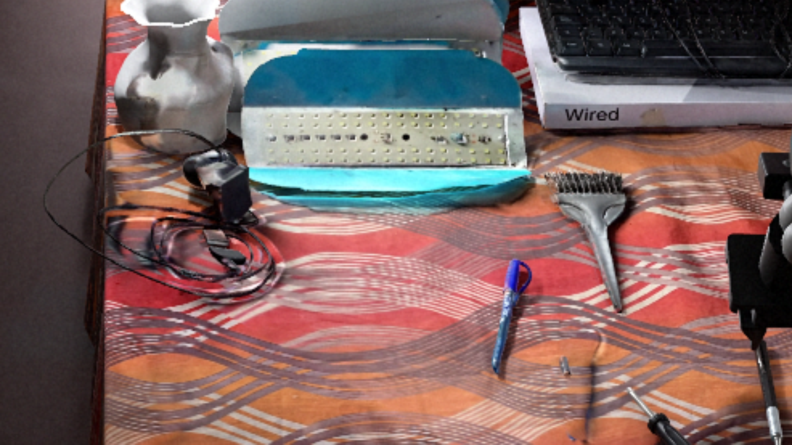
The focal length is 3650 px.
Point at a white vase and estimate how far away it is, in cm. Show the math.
Location: (161, 93)
Endpoints: (125, 57), (234, 66)
Size in pixels = √((234 − 125)² + (66 − 57)²) = 109 px
Real size ≈ 9.4 cm
Distance from the camera = focal length × real size / size in pixels = 3650 × 9.4 / 109 = 314.8 cm
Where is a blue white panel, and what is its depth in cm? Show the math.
Location: (323, 110)
Endpoints: (240, 119), (523, 119)
Size in pixels = 523 − 240 = 283 px
Real size ≈ 24.1 cm
Distance from the camera = focal length × real size / size in pixels = 3650 × 24.1 / 283 = 310.8 cm
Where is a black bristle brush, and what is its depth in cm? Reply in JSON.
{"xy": [595, 206], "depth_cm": 304.8}
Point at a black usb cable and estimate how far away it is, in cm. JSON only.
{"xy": [233, 256], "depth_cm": 295.4}
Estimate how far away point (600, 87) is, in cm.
316.8
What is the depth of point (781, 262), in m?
2.70
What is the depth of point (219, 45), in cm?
310.5
